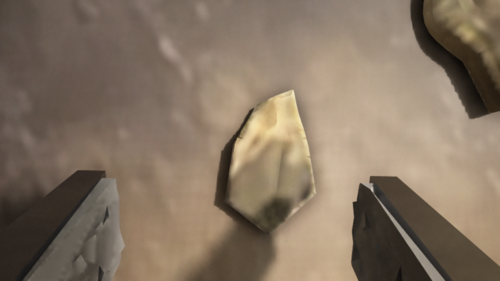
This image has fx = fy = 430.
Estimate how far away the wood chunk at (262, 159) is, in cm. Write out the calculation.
Real span ≈ 2.9 cm
Edges: (250, 114), (280, 225)
Span in the image = √((280 - 250)² + (225 - 114)²) = 115 px
Distance from the camera = focal length × real span / span in the image = 430 × 2.9 / 115 = 10.8 cm
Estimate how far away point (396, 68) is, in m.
0.118
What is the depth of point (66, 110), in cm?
11.3
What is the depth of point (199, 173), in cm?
11.3
